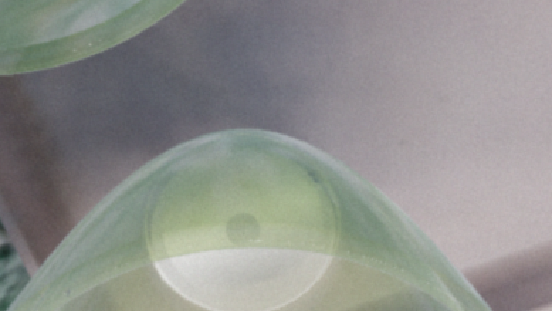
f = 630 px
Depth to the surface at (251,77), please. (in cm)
The z-distance from the camera to the surface at (251,77) is 14.9 centimetres.
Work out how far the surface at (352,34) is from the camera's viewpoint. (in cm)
From where the picture was taken, the surface at (352,34) is about 14.8 centimetres away.
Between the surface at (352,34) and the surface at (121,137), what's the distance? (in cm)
The distance from the surface at (352,34) to the surface at (121,137) is 6.1 centimetres.
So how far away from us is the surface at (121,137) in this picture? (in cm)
In this image, the depth of the surface at (121,137) is roughly 15.2 centimetres.
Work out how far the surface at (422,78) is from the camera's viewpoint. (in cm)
From the viewpoint of this photo, the surface at (422,78) is 15.2 centimetres away.
